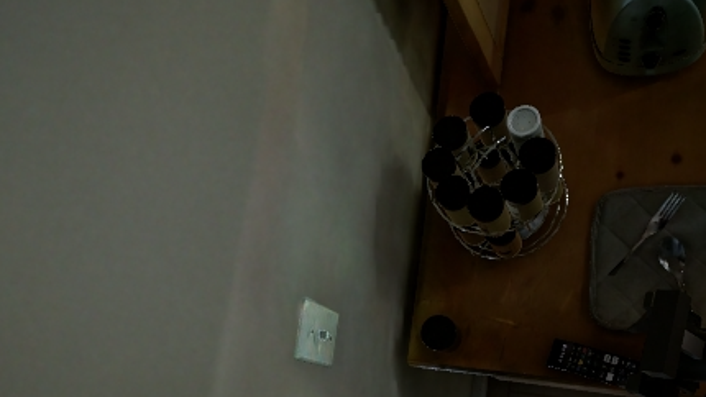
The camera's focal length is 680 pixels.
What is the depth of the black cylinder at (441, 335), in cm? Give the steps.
True span ≈ 6.4 cm
Endpoints: (426, 320), (455, 349)
Span in the image = √((455 - 426)² + (349 - 320)²) = 41 px
Distance from the camera = focal length · true span / span in the image = 680 · 6.4 / 41 = 106.1 cm
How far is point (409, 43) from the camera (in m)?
1.036
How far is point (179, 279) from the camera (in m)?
0.536
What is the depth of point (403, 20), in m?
0.997
